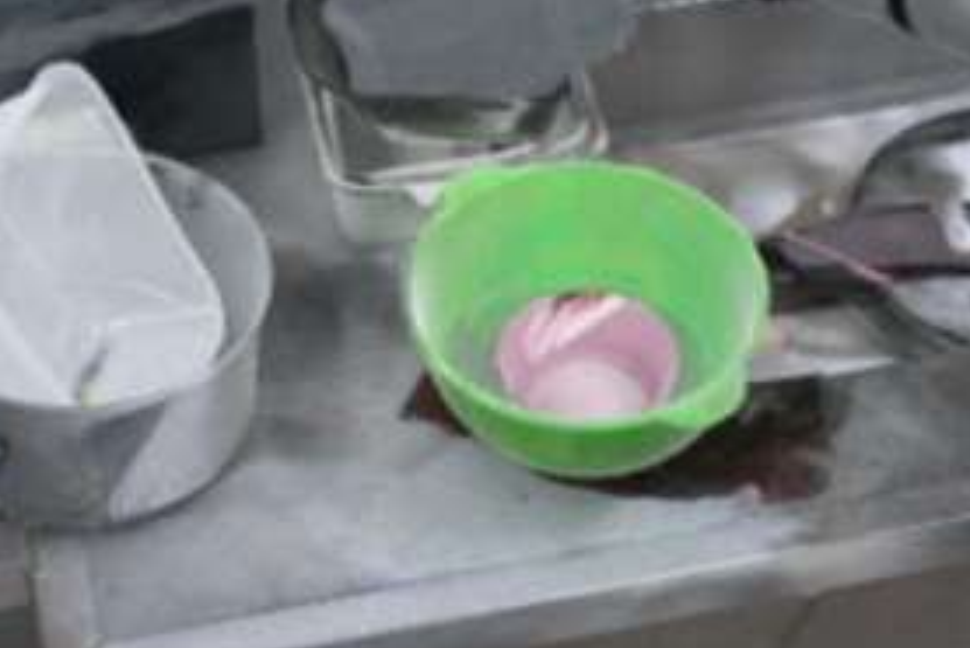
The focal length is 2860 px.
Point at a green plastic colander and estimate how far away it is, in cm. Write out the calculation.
Position in the image: (576, 246)
Edge pixels: (407, 318), (766, 318)
Size in pixels = 766 - 407 = 359 px
Real size ≈ 24.1 cm
Distance = focal length · real size / size in pixels = 2860 · 24.1 / 359 = 192.0 cm
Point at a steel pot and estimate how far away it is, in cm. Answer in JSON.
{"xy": [71, 467], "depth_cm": 189.6}
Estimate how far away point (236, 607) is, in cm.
189.4
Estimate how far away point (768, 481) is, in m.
1.95
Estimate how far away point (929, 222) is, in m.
2.30
